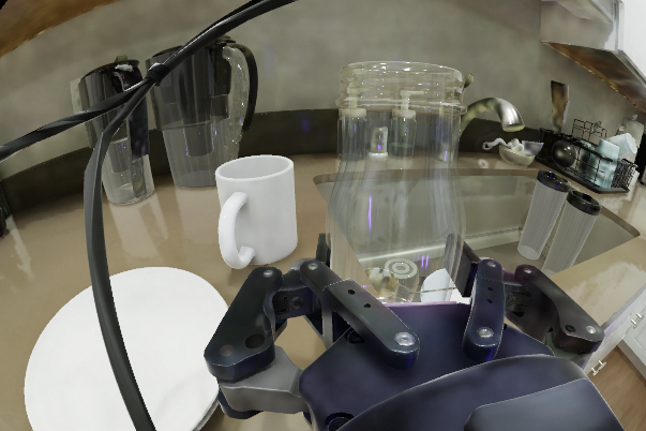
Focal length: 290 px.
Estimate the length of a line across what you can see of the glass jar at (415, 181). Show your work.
Real size ~ 5.6 cm
Opposite edges: (335, 181), (459, 182)
Apparent size = sqrt((459 - 335)**2 + (182 - 181)**2) = 124 px
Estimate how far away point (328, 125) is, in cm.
63.3
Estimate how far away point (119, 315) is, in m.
0.199
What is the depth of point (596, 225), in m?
0.556
